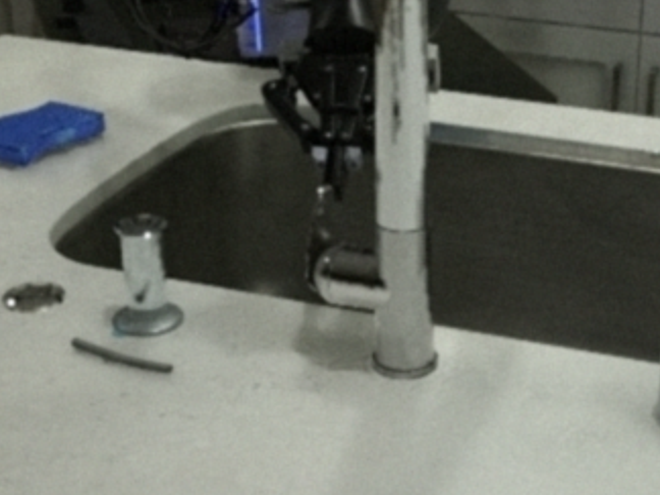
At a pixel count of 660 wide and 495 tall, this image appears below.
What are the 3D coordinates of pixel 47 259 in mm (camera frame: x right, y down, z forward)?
(-229, 10, 1252)

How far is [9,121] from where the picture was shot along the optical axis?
1469 millimetres

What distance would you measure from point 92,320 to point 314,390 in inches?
7.95

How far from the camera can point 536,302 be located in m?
1.543

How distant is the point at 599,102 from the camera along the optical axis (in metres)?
2.666

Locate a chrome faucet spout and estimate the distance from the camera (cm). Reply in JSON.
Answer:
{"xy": [398, 192], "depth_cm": 100.2}

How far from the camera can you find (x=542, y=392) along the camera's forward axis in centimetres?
103.6

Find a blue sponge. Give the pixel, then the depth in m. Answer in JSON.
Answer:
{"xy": [66, 125], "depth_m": 1.459}

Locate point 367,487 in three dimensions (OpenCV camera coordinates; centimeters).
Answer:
(2.4, 15.1, 94.0)

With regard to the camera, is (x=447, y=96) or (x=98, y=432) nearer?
(x=98, y=432)

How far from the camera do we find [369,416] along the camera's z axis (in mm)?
1016

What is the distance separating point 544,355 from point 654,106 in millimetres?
1625

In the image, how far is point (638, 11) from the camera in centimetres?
255.8

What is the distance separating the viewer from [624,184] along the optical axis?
1458 millimetres

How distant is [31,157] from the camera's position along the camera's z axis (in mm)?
1436

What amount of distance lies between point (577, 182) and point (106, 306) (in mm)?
528

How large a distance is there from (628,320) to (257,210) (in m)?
0.414
